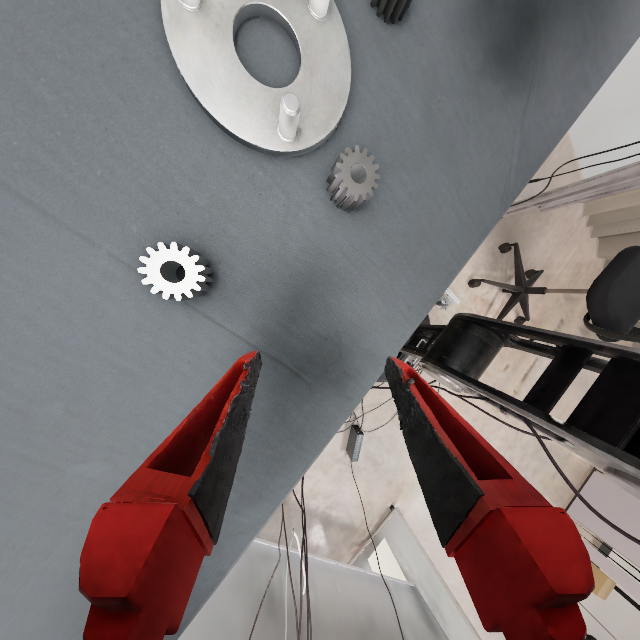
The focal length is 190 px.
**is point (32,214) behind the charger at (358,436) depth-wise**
No.

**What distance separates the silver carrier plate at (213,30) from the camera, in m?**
0.135 m or so.

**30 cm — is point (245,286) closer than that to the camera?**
Yes.

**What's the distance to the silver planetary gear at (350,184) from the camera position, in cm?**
About 16.2 cm from the camera.

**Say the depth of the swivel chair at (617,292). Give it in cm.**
The camera is 93.6 cm from the swivel chair at (617,292).

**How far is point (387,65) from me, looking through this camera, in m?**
Looks like 0.178 m.

